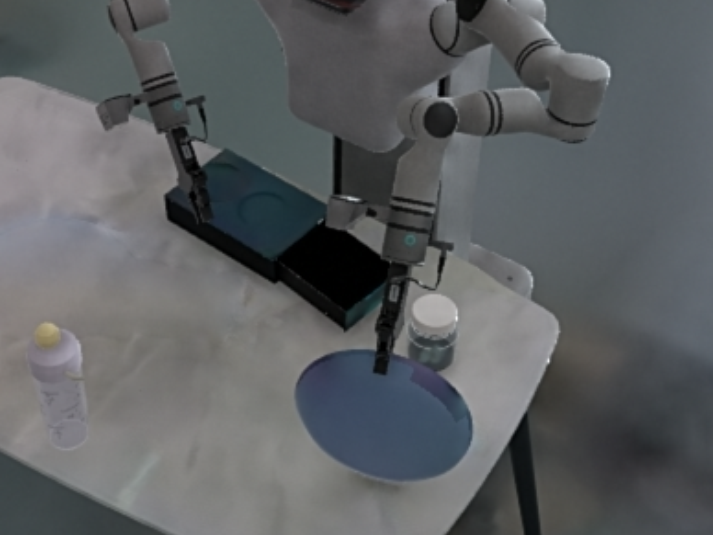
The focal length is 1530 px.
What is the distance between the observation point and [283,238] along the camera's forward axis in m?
2.47

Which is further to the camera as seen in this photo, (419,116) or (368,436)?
(368,436)

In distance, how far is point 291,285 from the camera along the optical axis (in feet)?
8.07

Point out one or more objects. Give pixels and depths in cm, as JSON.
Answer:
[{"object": "water bottle", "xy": [65, 399], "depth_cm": 215.7}, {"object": "blue round plate", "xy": [429, 436], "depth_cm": 202.2}]

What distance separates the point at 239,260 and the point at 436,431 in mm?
619

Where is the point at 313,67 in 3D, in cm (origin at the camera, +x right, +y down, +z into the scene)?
(-6.7, -31.0, 237.9)

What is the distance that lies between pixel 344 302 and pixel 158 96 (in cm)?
44.1

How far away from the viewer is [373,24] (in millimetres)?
2270

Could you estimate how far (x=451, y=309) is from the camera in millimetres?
2317

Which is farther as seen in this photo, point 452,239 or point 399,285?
point 452,239

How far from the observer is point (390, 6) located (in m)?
2.28

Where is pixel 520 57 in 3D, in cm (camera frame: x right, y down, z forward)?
(22.2, -28.3, 207.7)

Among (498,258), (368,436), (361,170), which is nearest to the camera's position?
(368,436)

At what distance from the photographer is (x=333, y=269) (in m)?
2.49

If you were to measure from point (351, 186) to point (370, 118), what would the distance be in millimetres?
427

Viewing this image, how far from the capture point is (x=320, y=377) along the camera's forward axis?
2.01 metres

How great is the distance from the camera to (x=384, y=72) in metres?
2.31

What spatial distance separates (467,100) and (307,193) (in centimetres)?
63.0
